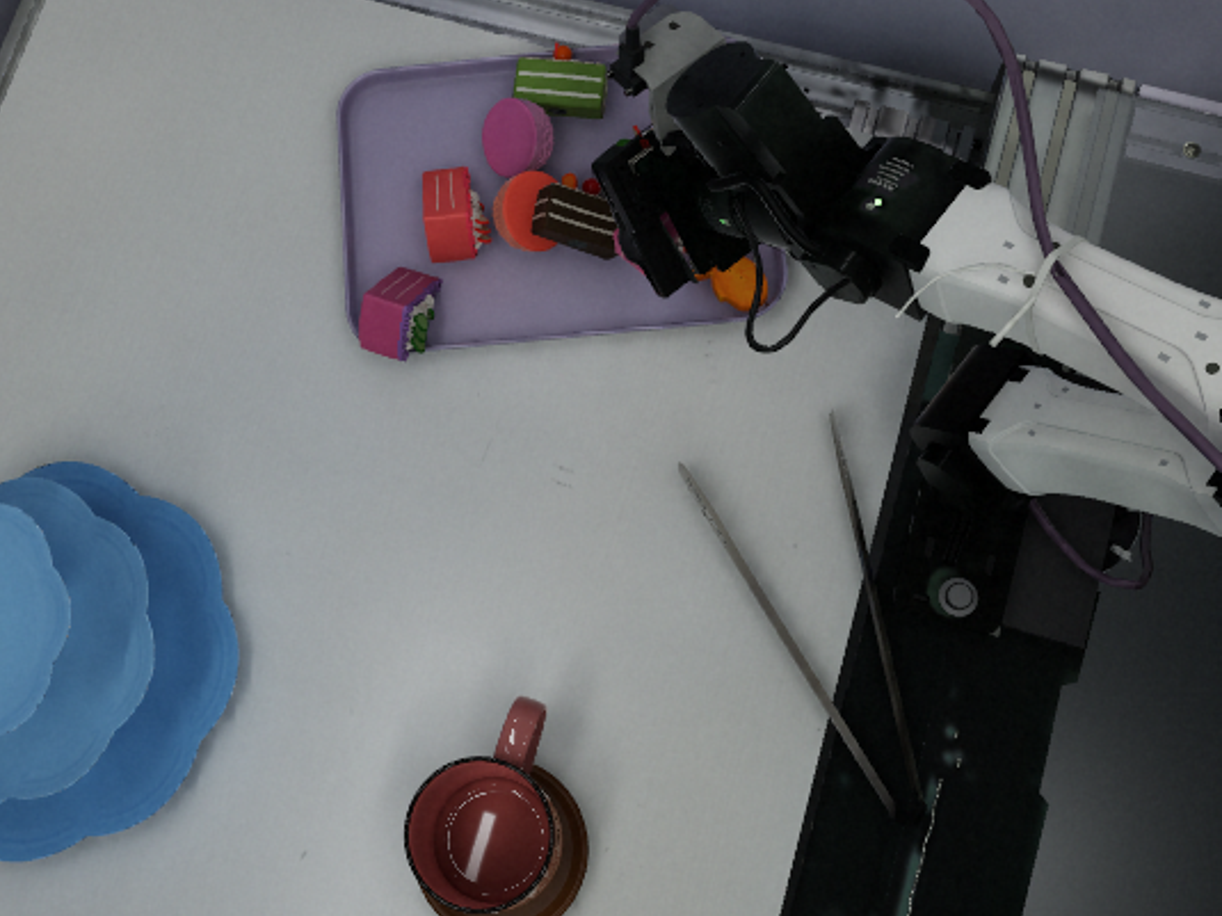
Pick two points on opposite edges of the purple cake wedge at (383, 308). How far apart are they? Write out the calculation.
Physical span: about 4.7 cm
Edge pixels: (360, 302), (426, 321)
Span in pixels = sqrt((426 - 360)^2 + (321 - 302)^2) = 69 px
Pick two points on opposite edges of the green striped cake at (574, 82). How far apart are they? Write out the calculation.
Physical span: about 6.7 cm
Edge pixels: (516, 74), (607, 87)
Span in pixels = sqrt((607 - 516)^2 + (87 - 74)^2) = 92 px
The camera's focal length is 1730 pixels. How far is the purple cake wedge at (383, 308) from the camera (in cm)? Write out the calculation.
Depth = focal length * physical span / span in pixels = 1730 * 4.7 / 69 = 117.8 cm
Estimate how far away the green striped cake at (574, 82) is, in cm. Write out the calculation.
Depth = focal length * physical span / span in pixels = 1730 * 6.7 / 92 = 126.0 cm
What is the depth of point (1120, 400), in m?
0.933
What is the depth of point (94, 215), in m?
1.283
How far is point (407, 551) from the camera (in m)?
1.185
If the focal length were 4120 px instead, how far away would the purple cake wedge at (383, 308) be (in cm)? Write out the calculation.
Depth = focal length * physical span / span in pixels = 4120 * 4.7 / 69 = 280.6 cm
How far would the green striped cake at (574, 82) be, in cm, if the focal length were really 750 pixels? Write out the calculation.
Depth = focal length * physical span / span in pixels = 750 * 6.7 / 92 = 54.6 cm
